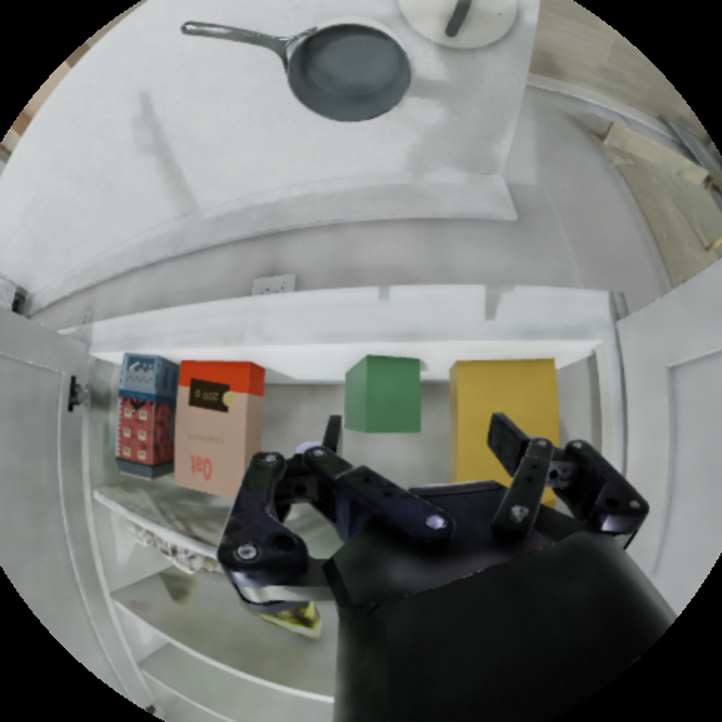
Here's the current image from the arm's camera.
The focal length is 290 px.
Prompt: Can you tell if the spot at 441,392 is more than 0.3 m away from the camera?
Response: yep

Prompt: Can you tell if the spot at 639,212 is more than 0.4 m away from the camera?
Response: yep

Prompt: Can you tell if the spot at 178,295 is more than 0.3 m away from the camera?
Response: yep

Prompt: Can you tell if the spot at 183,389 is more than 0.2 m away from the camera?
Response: yep

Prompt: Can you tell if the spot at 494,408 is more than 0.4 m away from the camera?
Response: nope

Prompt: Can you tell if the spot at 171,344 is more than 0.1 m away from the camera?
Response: yep

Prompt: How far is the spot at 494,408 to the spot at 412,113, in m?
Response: 0.603 m

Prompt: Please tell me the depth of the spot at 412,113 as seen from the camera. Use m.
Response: 0.444 m

